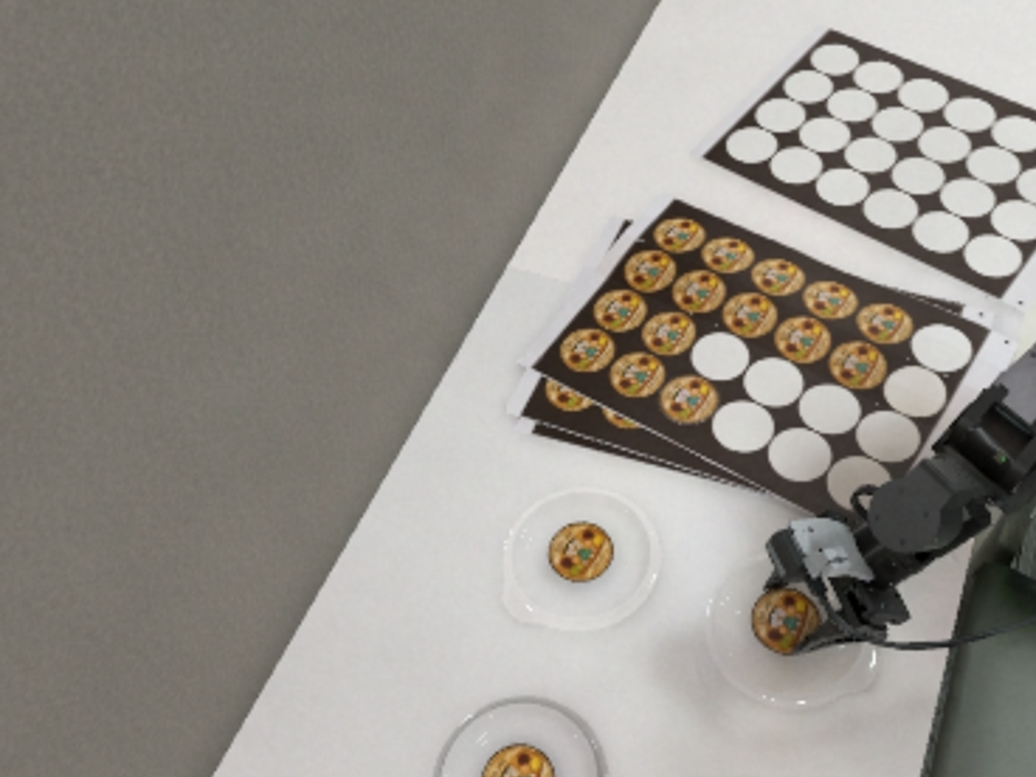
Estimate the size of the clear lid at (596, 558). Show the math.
Actual size ≈ 15.2 cm
Edge pixels: (504, 558), (661, 558)
Size in the image = 661 - 504 = 157 px
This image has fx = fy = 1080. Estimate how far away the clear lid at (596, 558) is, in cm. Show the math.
Depth = focal length * actual size / size in the image = 1080 * 15.2 / 157 = 104.6 cm
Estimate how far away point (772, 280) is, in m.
1.233
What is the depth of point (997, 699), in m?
1.246
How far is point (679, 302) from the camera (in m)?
1.227
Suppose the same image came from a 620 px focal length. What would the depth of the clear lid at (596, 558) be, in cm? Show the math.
Depth = focal length * actual size / size in the image = 620 * 15.2 / 157 = 60.0 cm
